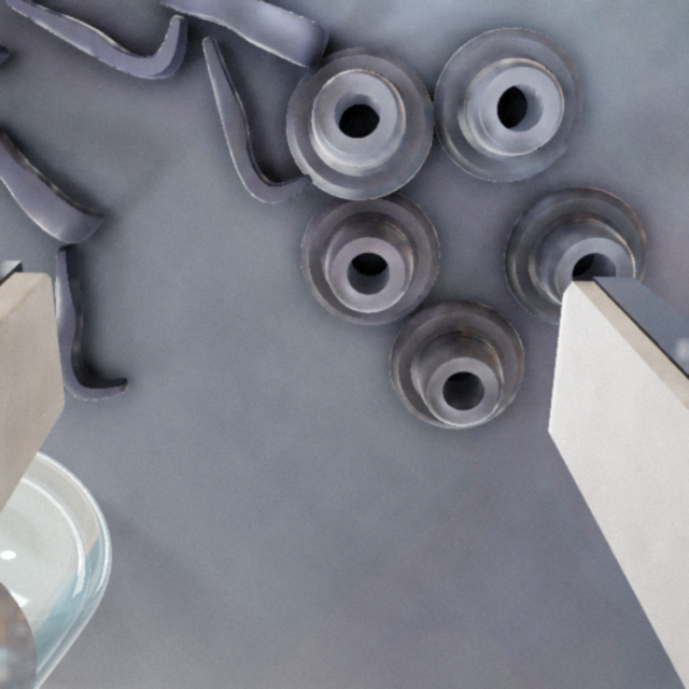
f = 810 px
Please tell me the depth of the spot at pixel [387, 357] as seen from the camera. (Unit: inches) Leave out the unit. 7.9
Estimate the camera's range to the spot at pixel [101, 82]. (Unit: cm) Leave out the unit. 18.5
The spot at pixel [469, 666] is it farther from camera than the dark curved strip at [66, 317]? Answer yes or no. Yes.
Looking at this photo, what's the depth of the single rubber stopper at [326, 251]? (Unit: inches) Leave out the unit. 7.4
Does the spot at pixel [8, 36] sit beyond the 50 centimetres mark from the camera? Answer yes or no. No.
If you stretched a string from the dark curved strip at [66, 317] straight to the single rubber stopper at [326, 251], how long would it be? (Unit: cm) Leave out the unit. 6.5
